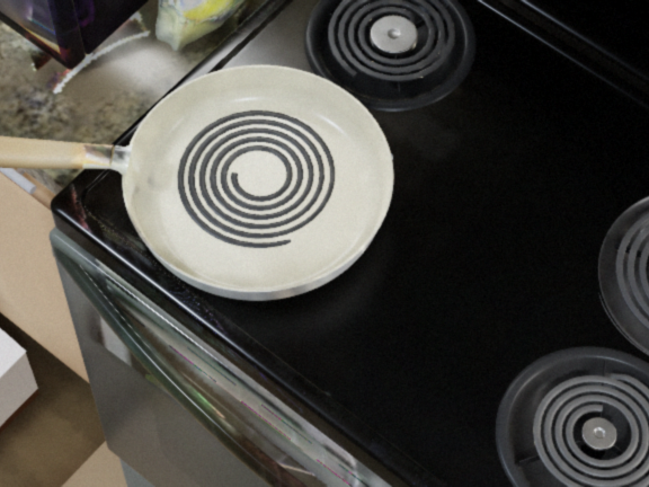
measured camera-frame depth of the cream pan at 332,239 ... 1.7 m
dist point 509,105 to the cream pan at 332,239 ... 0.3 m
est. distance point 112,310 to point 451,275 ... 0.4 m
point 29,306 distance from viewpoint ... 2.4 m
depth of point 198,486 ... 2.1 m
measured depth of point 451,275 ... 1.7 m
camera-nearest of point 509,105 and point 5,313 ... point 509,105
